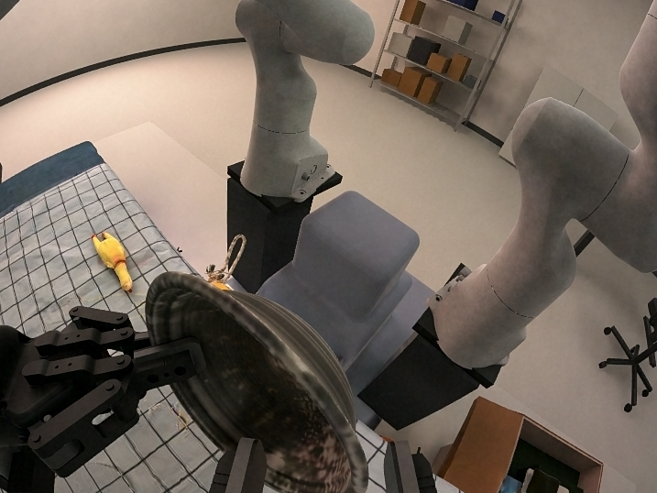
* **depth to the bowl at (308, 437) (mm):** 151
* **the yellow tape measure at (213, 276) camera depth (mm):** 451
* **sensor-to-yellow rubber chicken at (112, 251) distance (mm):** 426
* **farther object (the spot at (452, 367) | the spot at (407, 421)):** spot at (407, 421)
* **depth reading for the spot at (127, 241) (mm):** 477
